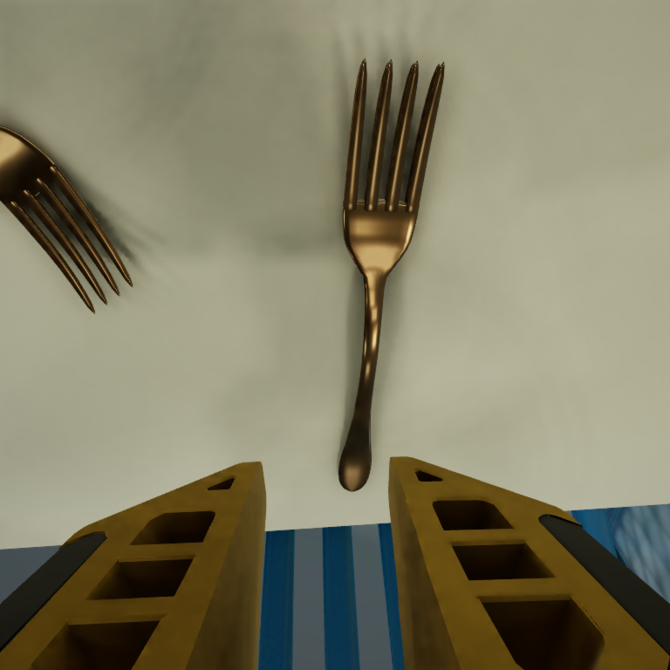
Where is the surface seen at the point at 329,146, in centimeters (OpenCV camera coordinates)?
(-0.2, -6.2, 13.4)

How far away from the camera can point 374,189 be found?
0.433ft

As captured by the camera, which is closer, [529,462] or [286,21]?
[286,21]

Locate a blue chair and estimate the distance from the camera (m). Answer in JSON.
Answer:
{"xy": [338, 609], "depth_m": 0.384}

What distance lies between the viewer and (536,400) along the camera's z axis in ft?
0.649

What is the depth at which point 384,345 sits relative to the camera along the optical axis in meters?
0.179

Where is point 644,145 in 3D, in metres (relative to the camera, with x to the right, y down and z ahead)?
(0.103, -0.063, 0.134)

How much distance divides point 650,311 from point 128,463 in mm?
265

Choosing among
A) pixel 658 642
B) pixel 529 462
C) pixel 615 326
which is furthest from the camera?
pixel 529 462

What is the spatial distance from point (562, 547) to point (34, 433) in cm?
24.3

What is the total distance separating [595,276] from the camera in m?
0.160

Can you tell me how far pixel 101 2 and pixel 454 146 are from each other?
4.38 inches

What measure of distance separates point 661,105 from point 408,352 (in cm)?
11.9

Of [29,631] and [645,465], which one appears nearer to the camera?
[29,631]

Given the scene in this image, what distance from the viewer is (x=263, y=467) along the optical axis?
0.225m

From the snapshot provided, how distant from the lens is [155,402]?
0.647ft

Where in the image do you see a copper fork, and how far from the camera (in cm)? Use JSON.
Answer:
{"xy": [25, 167], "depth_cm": 13.4}

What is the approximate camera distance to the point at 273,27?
11.6 cm

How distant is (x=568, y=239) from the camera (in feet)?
0.498
